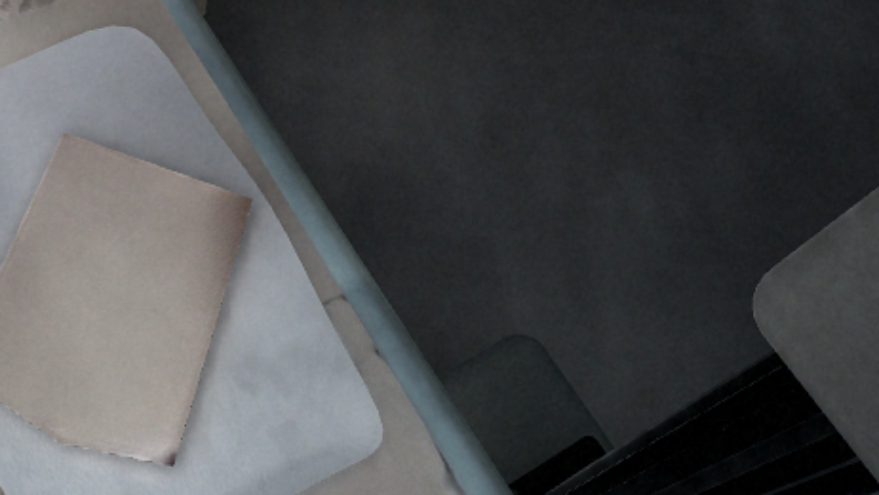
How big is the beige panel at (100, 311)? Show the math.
Actual size ≈ 18.3 cm
Edge pixels: (55, 441), (153, 163)
Size in pixels = √((153 - 55)² + (441 - 163)²) = 295 px
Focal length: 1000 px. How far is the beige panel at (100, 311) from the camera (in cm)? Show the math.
Distance = focal length · actual size / size in pixels = 1000 · 18.3 / 295 = 62.0 cm
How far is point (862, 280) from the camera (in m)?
0.384
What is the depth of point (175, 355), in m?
0.591
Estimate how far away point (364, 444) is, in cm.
59.5
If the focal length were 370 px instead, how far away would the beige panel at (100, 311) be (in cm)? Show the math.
Distance = focal length · actual size / size in pixels = 370 · 18.3 / 295 = 23.0 cm
